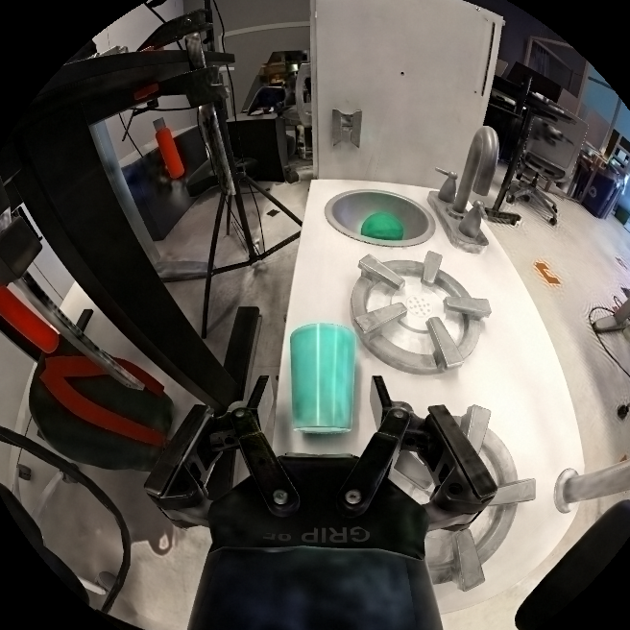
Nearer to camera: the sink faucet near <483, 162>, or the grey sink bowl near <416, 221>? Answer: The sink faucet.
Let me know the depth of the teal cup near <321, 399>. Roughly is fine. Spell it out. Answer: Six inches.
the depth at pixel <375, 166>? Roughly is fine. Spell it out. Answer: Sixteen inches.
